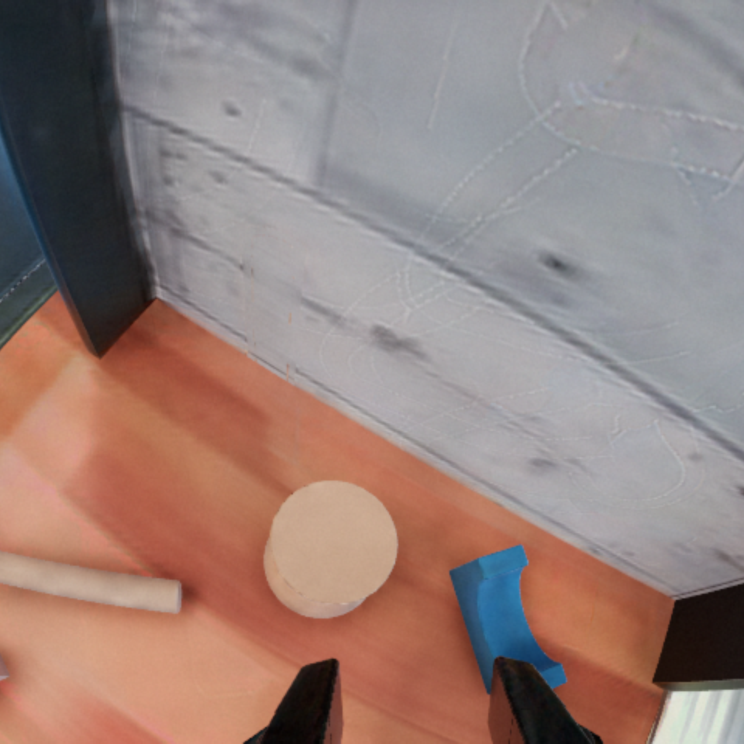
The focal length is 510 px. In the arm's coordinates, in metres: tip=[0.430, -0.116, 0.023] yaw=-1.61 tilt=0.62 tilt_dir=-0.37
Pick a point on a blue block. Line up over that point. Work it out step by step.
Blue block: at (475, 583)
Spot straight below the gripper: (371, 675)
Error right in the picture ≈ 0.036 m
Error up in the picture ≈ 0.036 m
Picture right, in the arm's axes = (cos(yaw), sin(yaw)) = (cos(-1.61), sin(-1.61)) = (-0.039, -0.999)
Picture up, in the arm's axes = (-sin(yaw), cos(yaw)) = (0.999, -0.039)
Move = error right * picture right + error up * picture up = 0.036 * (-0.039, -0.999) + 0.036 * (0.999, -0.039) = (0.035, -0.037) m
Target = tip + move = (0.430, -0.116) + (0.035, -0.037) = (0.465, -0.153) m
Length of the move = sqrt(0.035^2 + (-0.037)^2) = 0.051 m
Already lined up (within 0.02 m)? 0.051 >= 0.02, so no
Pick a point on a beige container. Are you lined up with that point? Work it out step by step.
Beige container: at (343, 529)
Spot straight below the gripper: (371, 675)
Error right in the picture ≈ -0.019 m
Error up in the picture ≈ 0.050 m
Picture right, in the arm's axes = (cos(yaw), sin(yaw)) = (cos(-1.61), sin(-1.61)) = (-0.039, -0.999)
Picture up, in the arm's axes = (-sin(yaw), cos(yaw)) = (0.999, -0.039)
Move = error right * picture right + error up * picture up = -0.019 * (-0.039, -0.999) + 0.050 * (0.999, -0.039) = (0.051, 0.017) m
Target = tip + move = (0.430, -0.116) + (0.051, 0.017) = (0.481, -0.099) m
Length of the move = sqrt(0.051^2 + 0.017^2) = 0.054 m
Lined up (within 0.02 m)? 0.054 >= 0.02, so no
